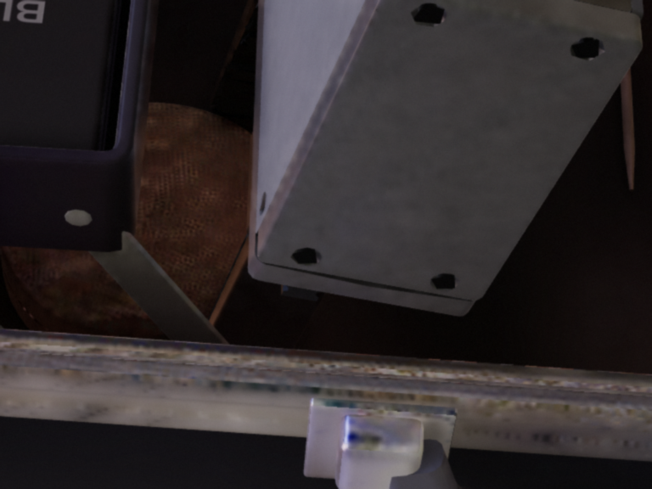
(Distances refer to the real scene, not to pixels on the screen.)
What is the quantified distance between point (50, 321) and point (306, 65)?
5.84 inches

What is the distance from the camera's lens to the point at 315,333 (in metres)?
0.515

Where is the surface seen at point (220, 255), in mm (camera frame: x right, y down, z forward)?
(-25, 3, 498)

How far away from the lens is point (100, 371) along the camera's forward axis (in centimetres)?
39.6

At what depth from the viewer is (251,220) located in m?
0.390

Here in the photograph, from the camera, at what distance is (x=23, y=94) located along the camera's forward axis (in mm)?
406

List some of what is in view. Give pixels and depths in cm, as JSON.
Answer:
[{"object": "thin stick", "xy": [627, 139], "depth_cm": 55.2}]

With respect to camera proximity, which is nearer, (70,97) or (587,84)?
(587,84)

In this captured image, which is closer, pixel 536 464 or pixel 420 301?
pixel 420 301

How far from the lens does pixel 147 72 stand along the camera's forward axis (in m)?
0.417

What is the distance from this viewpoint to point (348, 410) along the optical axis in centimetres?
39.8

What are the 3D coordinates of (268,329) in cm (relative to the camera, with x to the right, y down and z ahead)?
(-1.3, 1.9, 47.4)

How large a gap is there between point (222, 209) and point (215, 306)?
0.036 m

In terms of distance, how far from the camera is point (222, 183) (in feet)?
1.676

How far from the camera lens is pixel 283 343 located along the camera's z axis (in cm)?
47.9

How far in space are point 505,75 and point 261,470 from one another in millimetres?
121

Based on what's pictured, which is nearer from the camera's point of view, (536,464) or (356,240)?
(356,240)
